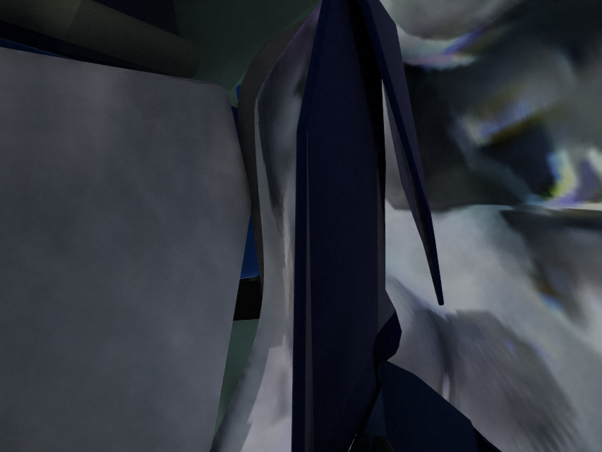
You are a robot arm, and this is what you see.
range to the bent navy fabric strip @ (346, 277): 8.4 centimeters
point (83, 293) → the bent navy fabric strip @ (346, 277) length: 23.4 centimeters
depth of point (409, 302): 22.1 centimeters
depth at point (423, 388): 13.2 centimeters
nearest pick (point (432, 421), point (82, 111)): point (432, 421)
